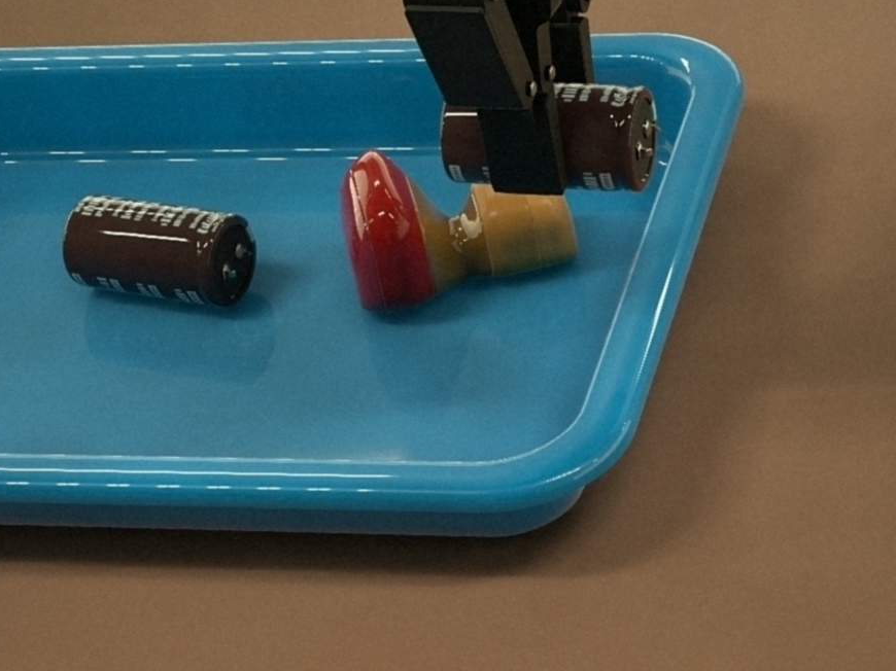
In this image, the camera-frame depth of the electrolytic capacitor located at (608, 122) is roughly 102.9 cm.
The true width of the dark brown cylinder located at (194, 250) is 3.2 cm.
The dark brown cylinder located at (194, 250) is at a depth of 116.2 cm.
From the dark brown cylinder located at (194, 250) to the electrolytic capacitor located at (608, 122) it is 19.1 cm.
